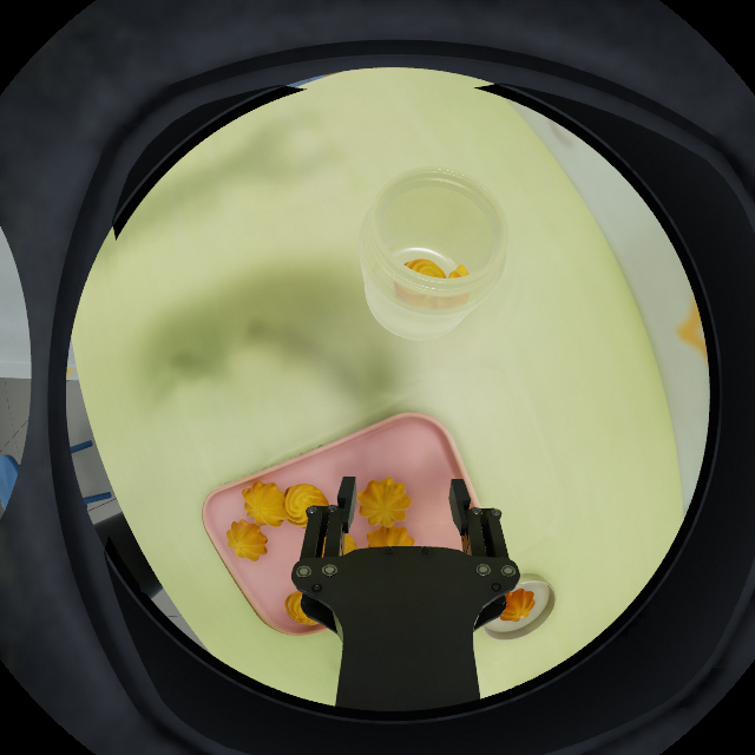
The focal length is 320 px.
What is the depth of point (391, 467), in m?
0.257
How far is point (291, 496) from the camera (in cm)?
24.8
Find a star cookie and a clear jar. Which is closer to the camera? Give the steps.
Star cookie: at (386, 500), depth ≈ 23.8 cm
Clear jar: at (396, 225), depth ≈ 21.5 cm
Comparison: 21.5 < 23.8
Answer: clear jar
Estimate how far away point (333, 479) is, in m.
0.257
